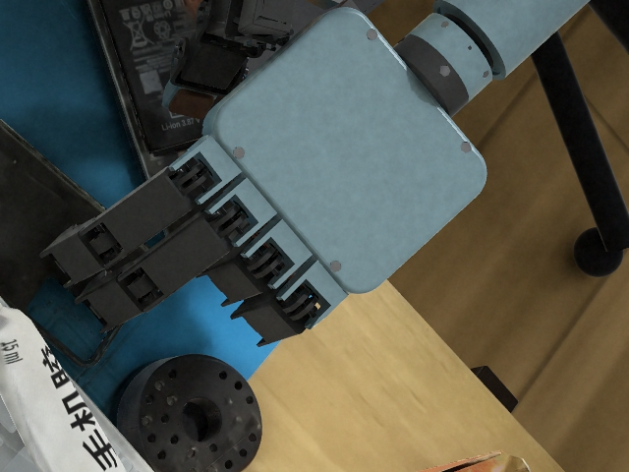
**Is the spot at pixel x=154, y=171 more distant from the camera than 70 cm? (yes/no)**
Yes

**What distance separates the spot at pixel x=195, y=233 from the camera? Tell me briefly.**
Roughly 102.9 cm.

**Say the depth of the spot at pixel x=128, y=63. Tell me briefly.**
114.9 cm or so.

**Range to the spot at pixel x=543, y=257? Tell me briefly.**
Somewhere near 226.2 cm.

**What depth does the camera see the spot at pixel x=82, y=383 at? Tell me briefly.**
The depth is 111.4 cm.

**How far does the spot at pixel x=71, y=457 lie from the point of view of this shot? Tell me briefly.**
It's 102.2 cm away.

**How far away from the viewer does the spot at pixel x=542, y=19 sit? Tell me briefly.**
105.6 cm or so.

